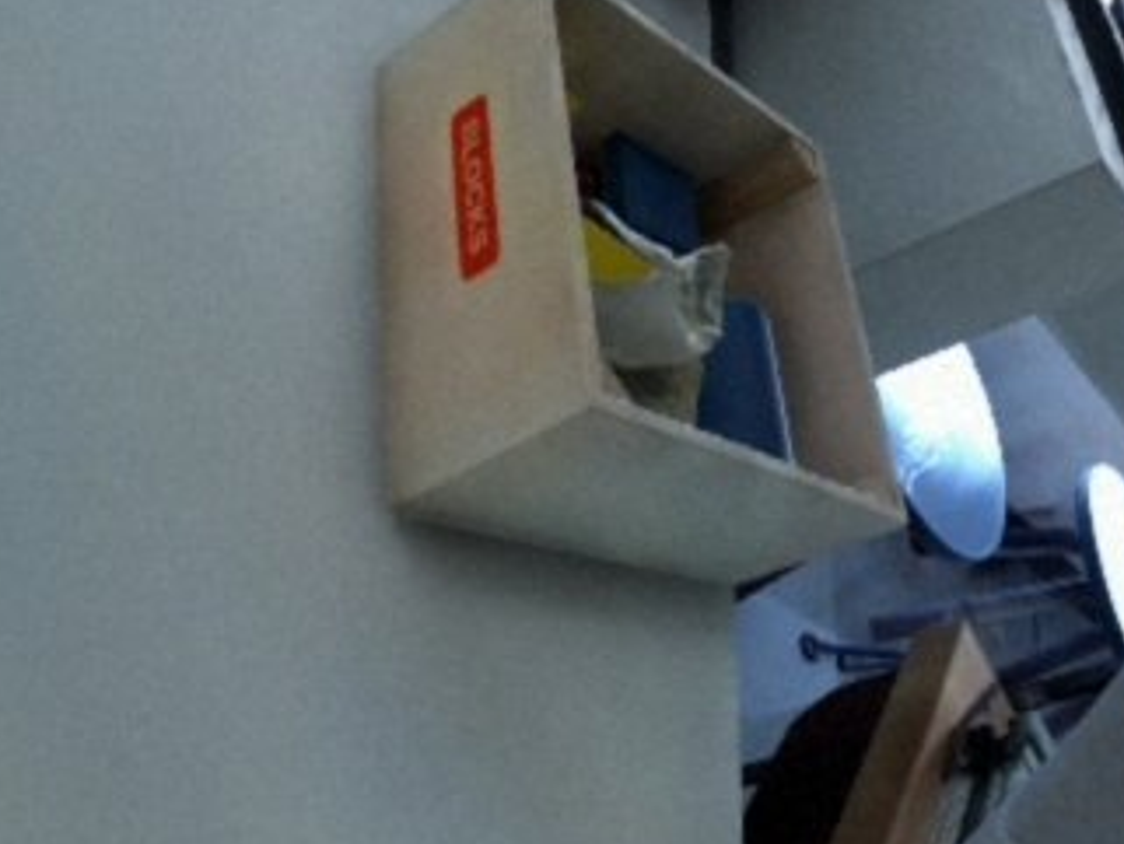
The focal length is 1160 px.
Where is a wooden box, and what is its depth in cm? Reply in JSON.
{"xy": [481, 295], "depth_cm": 24.6}
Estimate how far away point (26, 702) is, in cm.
17.5
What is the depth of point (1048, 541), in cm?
201.4
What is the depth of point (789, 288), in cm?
35.3
